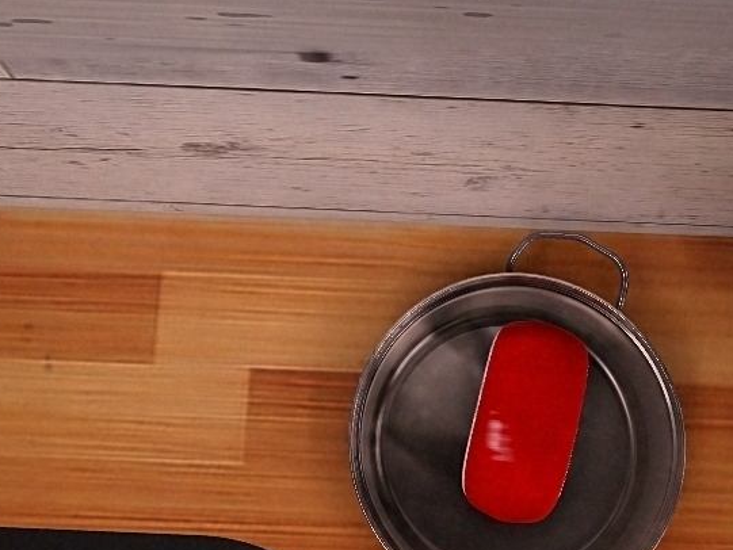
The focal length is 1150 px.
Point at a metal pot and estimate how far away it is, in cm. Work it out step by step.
Position in the image: (432, 533)
Endpoints: (366, 517), (675, 392)
Size in the image = √((675 - 366)² + (517 - 392)²) = 333 px
True size ≈ 9.9 cm
Depth = focal length · true size / size in the image = 1150 · 9.9 / 333 = 34.2 cm
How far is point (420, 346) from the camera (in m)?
0.374
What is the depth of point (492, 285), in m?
0.354
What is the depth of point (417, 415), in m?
0.369
